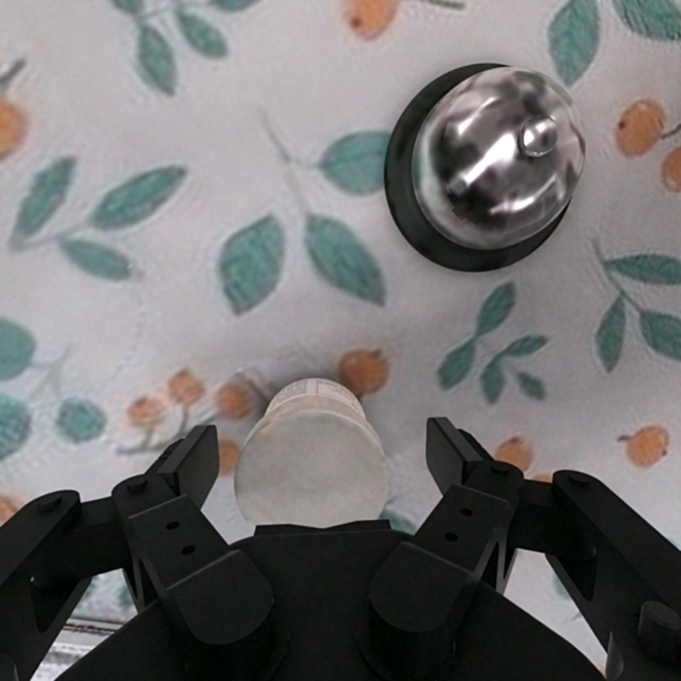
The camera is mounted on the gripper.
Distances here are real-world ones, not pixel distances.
Q: how far between the spot at pixel 360,209 and the spot at pixel 342,248
Round it.
A: 2 centimetres
Q: Is the spot at pixel 458,459 farther from the camera than the spot at pixel 121,397? (Y/N)
A: N
Q: How far away does the spot at pixel 430,1 sit from the point where this was shot? Round it.
A: 15 centimetres
Q: What's the length of the vector from the spot at pixel 96,169 to the spot at pixel 458,459? Round it.
A: 18 centimetres
Q: How far from the camera would you say the spot at pixel 360,209 is? Round it.
A: 16 centimetres
Q: What distance separates the spot at pixel 326,60 from the camera? Round it.
A: 15 centimetres
Q: Check: the spot at pixel 342,248 nearer than 20 centimetres to camera? (Y/N)
A: Y
